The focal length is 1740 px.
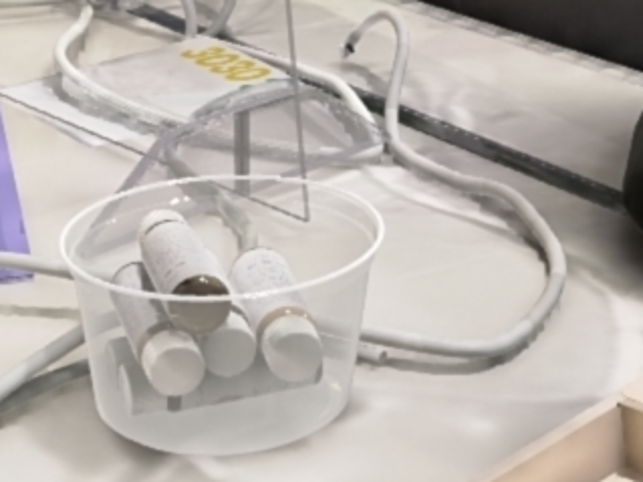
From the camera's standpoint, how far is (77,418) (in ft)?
2.22

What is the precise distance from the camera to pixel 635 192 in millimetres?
804

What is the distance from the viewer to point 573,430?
60.7cm

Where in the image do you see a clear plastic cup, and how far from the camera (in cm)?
[176, 380], 62.8 cm

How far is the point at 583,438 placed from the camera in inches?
24.09

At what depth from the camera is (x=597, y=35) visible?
3.604ft

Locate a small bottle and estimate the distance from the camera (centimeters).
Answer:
[176, 251], 65.8 centimeters

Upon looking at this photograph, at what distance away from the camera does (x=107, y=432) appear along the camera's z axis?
667 millimetres

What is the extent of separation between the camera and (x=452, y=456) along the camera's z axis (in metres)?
0.65

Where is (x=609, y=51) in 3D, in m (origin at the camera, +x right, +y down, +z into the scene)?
(0.179, -0.118, 1.094)

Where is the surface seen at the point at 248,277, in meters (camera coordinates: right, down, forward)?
(-0.029, 0.014, 0.687)

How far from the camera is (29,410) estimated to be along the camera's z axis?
26.94 inches
